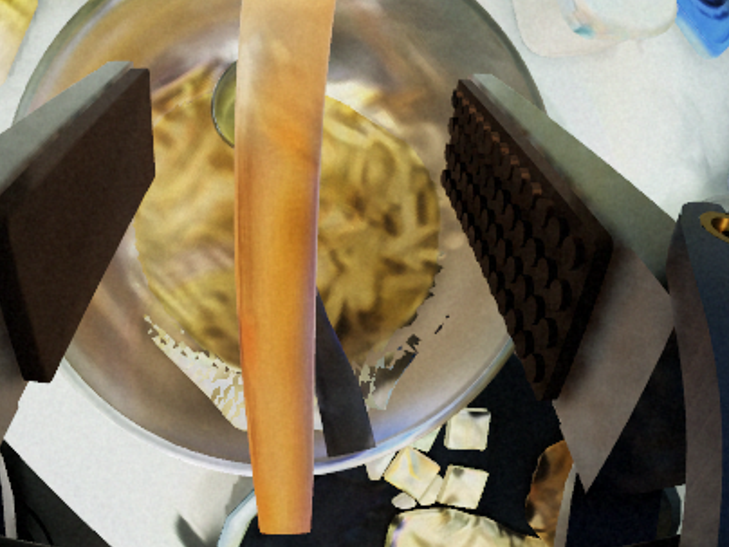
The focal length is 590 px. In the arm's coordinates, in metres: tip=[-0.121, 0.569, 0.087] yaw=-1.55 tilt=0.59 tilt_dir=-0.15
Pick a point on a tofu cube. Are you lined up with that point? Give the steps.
Tofu cube: at (470, 490)
Spot straight below the gripper: (279, 159)
Error right in the picture ≈ 0.124 m
Error up in the picture ≈ -0.148 m
Picture right, in the arm's axes = (cos(yaw), sin(yaw)) = (cos(-1.55), sin(-1.55)) = (0.021, -1.000)
Picture up, in the arm's axes = (-sin(yaw), cos(yaw)) = (1.000, 0.021)
Move = error right × picture right + error up × picture up = 0.124 × (0.021, -1.000) + (-0.148) × (1.000, 0.021) = (-0.145, -0.127) m
Target = tip + move = (-0.121, 0.569) + (-0.145, -0.127) = (-0.266, 0.442) m
Distance to move = √((-0.145)² + (-0.127)²) = 0.193 m
Lined up (within 0.02 m)? 0.193 ≥ 0.02, so no
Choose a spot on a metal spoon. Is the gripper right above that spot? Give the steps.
Metal spoon: at (340, 407)
Spot straight below the gripper: (279, 159)
Error right in the picture ≈ 0.030 m
Error up in the picture ≈ -0.076 m
Picture right, in the arm's axes = (cos(yaw), sin(yaw)) = (cos(-1.55), sin(-1.55)) = (0.021, -1.000)
Picture up, in the arm's axes = (-sin(yaw), cos(yaw)) = (1.000, 0.021)
Move = error right × picture right + error up × picture up = 0.030 × (0.021, -1.000) + (-0.076) × (1.000, 0.021) = (-0.075, -0.032) m
Target = tip + move = (-0.121, 0.569) + (-0.075, -0.032) = (-0.196, 0.537) m
Distance to move = √((-0.075)² + (-0.032)²) = 0.082 m
Lined up (within 0.02 m)? 0.082 ≥ 0.02, so no
